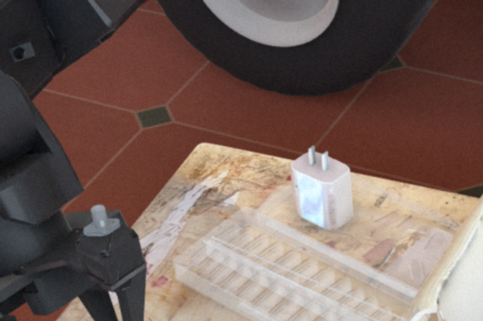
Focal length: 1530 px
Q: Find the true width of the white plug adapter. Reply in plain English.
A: The white plug adapter is roughly 44 mm across.
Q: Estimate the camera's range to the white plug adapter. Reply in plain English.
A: The range from the camera to the white plug adapter is 1096 mm.
